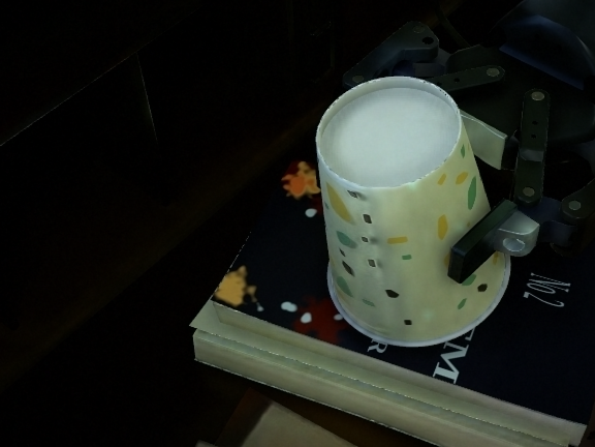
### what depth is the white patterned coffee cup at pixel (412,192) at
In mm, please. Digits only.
375

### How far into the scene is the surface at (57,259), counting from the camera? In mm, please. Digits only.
569

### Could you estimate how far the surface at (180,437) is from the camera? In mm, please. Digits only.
497

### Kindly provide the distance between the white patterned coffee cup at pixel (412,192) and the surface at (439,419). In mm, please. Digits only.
148

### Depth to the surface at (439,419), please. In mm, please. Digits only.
472

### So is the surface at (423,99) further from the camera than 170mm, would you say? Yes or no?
Yes.

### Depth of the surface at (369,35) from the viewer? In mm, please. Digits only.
676

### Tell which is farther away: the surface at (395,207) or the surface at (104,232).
surface at (104,232)

